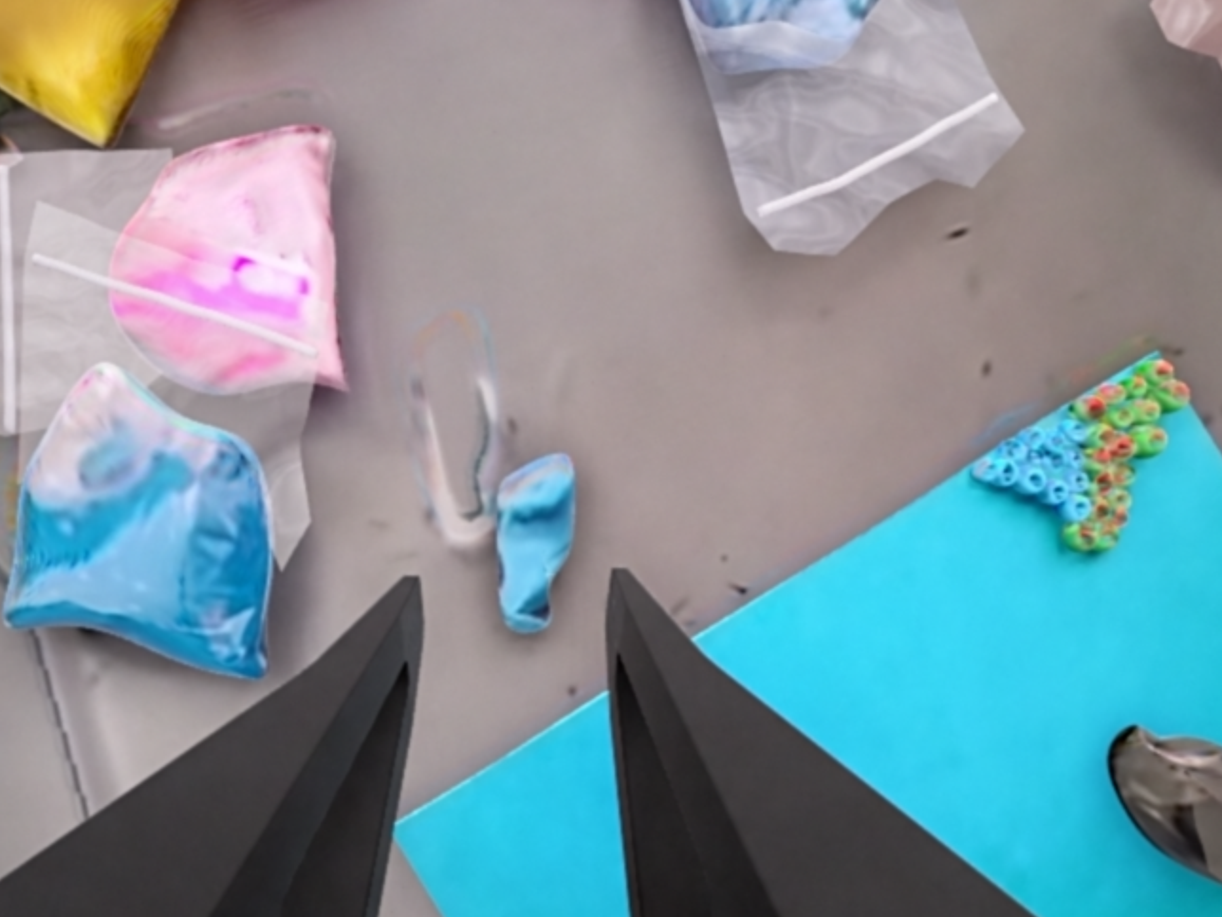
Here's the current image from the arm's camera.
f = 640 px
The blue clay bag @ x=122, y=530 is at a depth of 0.124 metres.
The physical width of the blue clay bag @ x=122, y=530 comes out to 0.055 metres.
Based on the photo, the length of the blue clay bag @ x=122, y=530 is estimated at 0.080 metres.
